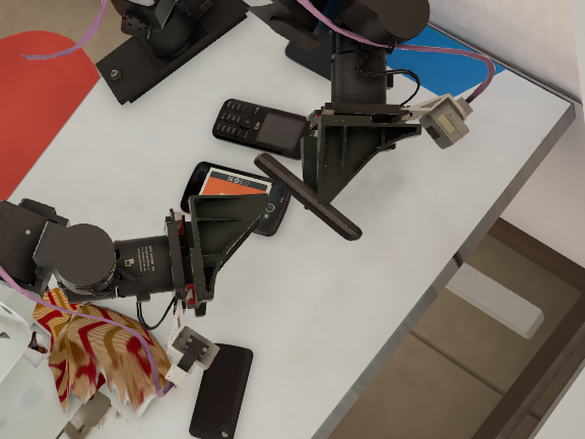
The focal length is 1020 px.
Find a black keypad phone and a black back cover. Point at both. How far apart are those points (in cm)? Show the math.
Black keypad phone: pixel (261, 124), depth ≈ 121.9 cm
Black back cover: pixel (264, 162), depth ≈ 105.5 cm
Gap across the image ≈ 5.5 cm
Depth gap = 121.9 - 105.5 = 16.4 cm
Distance = √(gap across the image² + depth gap²) = √(5.5² + 16.4²) = 17.3 cm
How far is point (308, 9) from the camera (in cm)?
99.6
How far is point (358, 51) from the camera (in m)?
1.017
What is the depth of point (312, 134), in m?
1.189
